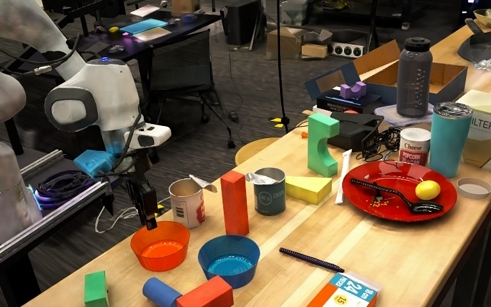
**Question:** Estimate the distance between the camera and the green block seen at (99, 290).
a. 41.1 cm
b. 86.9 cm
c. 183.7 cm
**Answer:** b

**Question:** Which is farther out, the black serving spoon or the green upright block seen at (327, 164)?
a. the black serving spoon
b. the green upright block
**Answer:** b

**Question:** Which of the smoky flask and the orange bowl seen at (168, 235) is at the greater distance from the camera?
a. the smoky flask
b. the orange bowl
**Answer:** a

